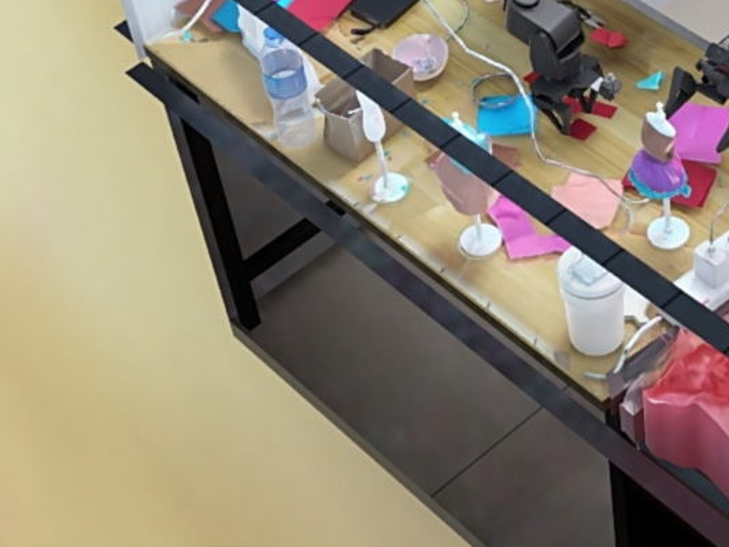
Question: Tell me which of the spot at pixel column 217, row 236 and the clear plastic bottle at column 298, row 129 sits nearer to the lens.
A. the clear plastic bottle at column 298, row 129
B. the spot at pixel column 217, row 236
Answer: A. the clear plastic bottle at column 298, row 129

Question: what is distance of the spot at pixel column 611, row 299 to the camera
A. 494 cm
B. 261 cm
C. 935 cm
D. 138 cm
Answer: B. 261 cm

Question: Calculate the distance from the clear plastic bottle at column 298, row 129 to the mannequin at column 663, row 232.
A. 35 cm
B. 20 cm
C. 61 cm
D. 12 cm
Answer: C. 61 cm

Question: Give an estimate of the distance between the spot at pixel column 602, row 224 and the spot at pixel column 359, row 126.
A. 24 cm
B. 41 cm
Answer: B. 41 cm

